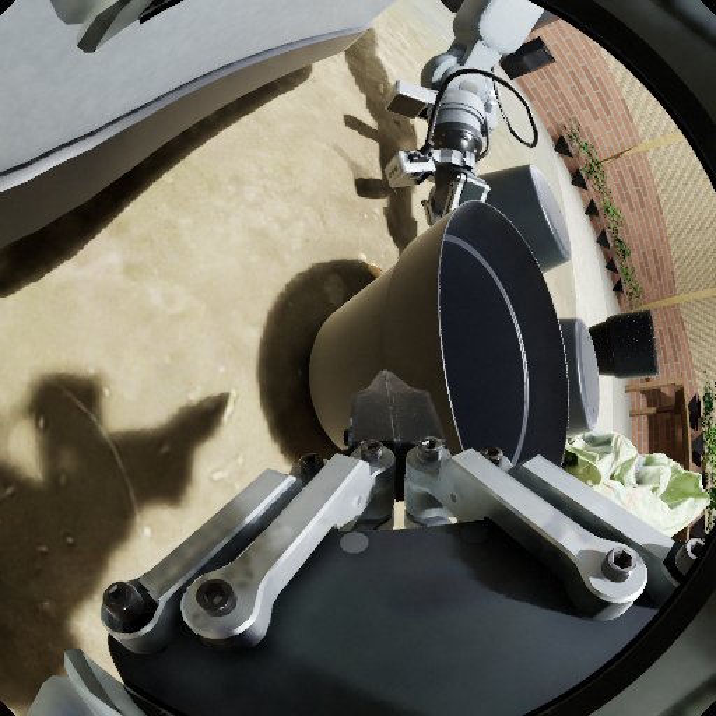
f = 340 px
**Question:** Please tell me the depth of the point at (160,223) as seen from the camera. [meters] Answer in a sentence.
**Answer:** The point at (160,223) is at a depth of 0.213m.

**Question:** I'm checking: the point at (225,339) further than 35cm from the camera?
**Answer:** no

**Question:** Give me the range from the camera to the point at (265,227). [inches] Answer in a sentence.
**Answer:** From the lens, the point at (265,227) is about 10.8in away.

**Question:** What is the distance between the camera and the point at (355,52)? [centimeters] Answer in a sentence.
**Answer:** The range from the camera to the point at (355,52) is 42.3cm.

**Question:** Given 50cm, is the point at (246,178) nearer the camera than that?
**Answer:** yes

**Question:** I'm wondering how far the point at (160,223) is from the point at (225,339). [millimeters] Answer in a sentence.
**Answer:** A string stretched from the point at (225,339) to the point at (160,223) would measure 104mm.

